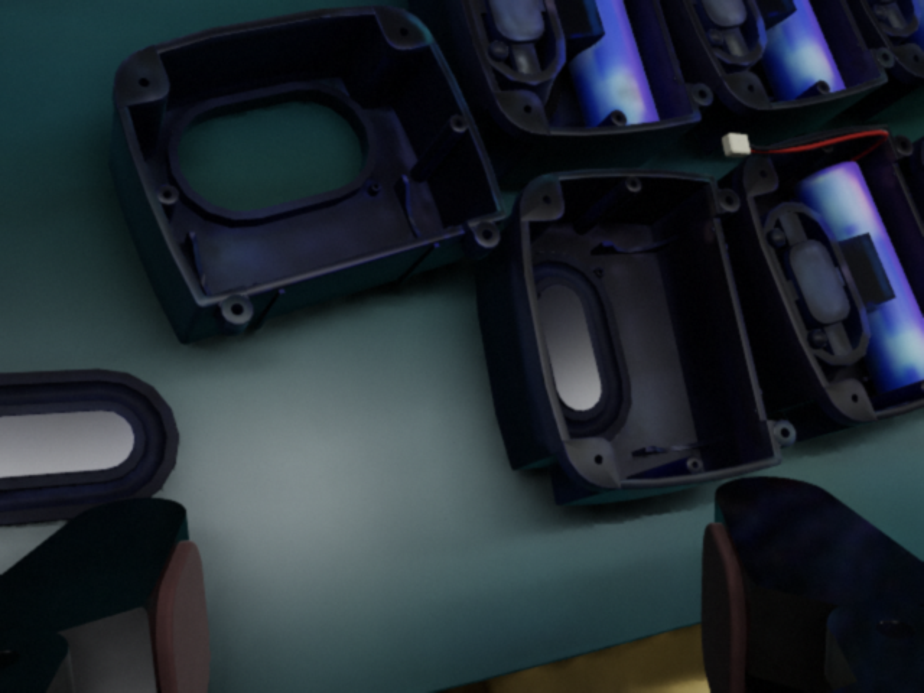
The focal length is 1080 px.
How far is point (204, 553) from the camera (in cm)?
23.1
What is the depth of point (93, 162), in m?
0.246
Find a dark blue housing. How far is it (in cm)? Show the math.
Location: (211, 266)
Edge pixels: (122, 212), (466, 105)
Apparent size = sqrt((466 - 122)^2 + (212 - 105)^2) = 360 px
True size: about 8.1 cm
Depth = focal length * true size / apparent size = 1080 * 8.1 / 360 = 24.3 cm
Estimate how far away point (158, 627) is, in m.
0.167
